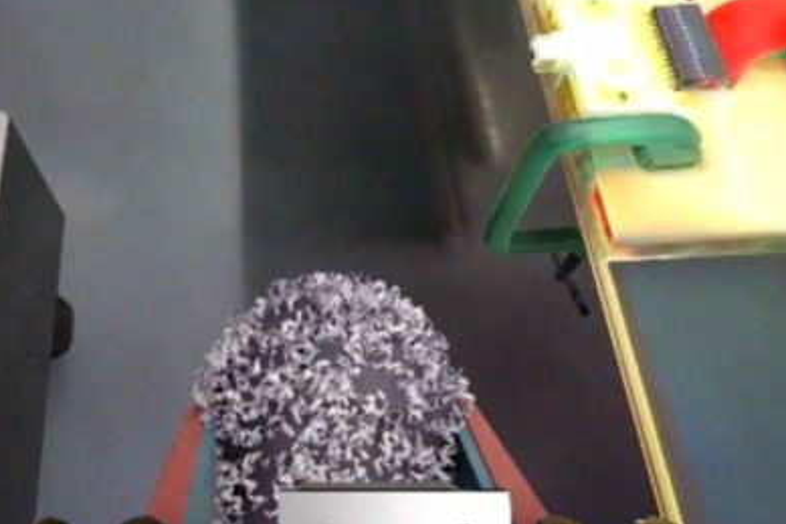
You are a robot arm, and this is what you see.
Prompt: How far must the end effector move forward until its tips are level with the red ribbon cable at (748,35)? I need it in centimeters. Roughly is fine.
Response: 6 centimeters or so.

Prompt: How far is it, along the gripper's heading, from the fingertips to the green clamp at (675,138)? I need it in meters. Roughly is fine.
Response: Still 0.03 meters.

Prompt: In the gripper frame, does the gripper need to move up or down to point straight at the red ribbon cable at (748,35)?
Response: The gripper should go up.

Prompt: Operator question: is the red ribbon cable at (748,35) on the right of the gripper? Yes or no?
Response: Yes.

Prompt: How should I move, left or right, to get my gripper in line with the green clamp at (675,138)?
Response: Should be right.

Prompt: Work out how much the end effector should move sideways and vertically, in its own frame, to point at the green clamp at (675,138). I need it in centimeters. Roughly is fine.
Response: Shift 11 centimeters right and 8 centimeters up.

